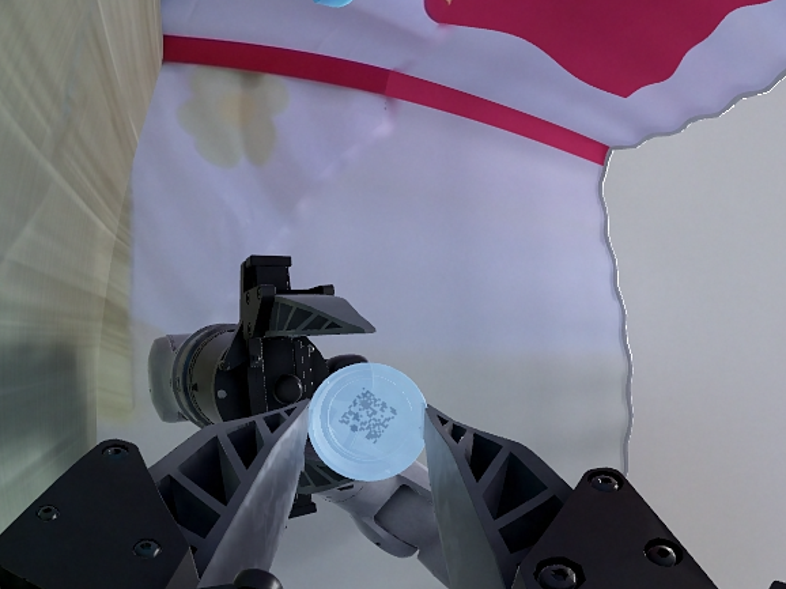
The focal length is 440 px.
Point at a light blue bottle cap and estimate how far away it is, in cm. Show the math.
Pixel: (361, 422)
Endpoints: (308, 417), (423, 425)
Apparent span = sqrt((423 - 308)^2 + (425 - 417)^2) = 115 px
Real span ≈ 3.1 cm
Distance from the camera = focal length * real span / apparent span = 440 * 3.1 / 115 = 11.9 cm
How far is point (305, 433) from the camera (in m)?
0.105
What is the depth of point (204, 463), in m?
0.073
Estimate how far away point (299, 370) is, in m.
0.222
